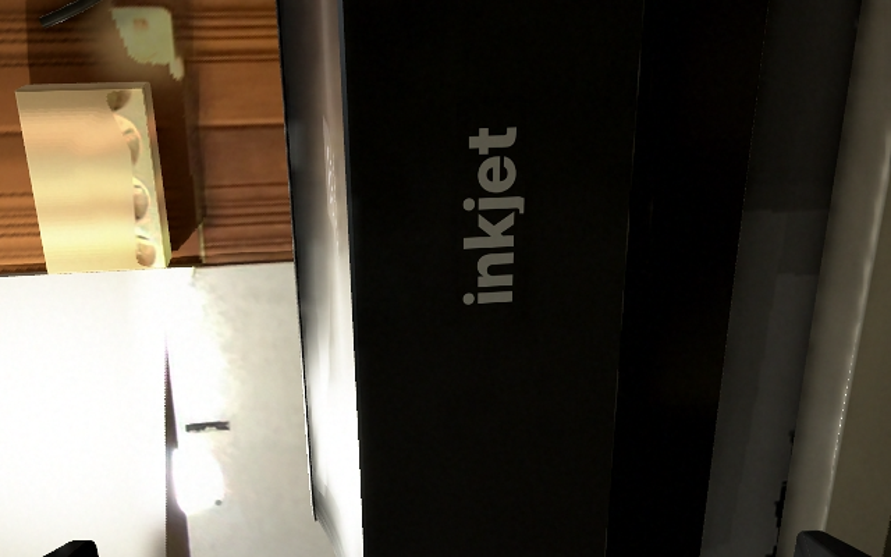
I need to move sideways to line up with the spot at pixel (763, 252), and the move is 3 inches to the right.
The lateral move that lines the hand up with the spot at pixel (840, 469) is 4 inches to the right.
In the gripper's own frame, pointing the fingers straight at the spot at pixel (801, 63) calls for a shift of 3 inches to the right and 2 inches up.
